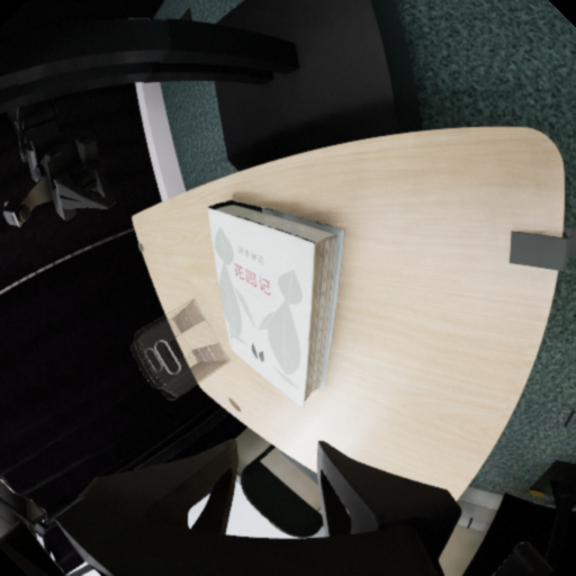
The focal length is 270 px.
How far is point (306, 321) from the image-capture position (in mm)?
227

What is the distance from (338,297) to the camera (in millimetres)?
247

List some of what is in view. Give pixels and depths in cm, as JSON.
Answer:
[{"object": "white hardcover book", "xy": [278, 315], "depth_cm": 25.5}]

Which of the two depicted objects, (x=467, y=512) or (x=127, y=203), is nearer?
(x=467, y=512)

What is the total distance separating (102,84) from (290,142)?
1.617 ft

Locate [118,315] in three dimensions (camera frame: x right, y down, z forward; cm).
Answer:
(-104.8, 17.1, 142.4)

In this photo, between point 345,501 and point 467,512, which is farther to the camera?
point 467,512

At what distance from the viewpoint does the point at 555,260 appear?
102 mm

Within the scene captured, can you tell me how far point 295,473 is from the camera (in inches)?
59.92

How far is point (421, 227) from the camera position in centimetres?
16.5

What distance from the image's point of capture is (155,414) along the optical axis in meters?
1.561

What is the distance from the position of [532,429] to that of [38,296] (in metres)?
2.446

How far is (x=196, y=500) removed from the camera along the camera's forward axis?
0.180 feet

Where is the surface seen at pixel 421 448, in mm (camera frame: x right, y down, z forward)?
(157, 188, 248)

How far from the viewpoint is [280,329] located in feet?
0.859

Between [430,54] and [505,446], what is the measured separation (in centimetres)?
148.9

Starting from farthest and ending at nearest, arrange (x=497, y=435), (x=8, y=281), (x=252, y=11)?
(x=8, y=281) > (x=252, y=11) > (x=497, y=435)

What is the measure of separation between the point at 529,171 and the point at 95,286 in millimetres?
1756
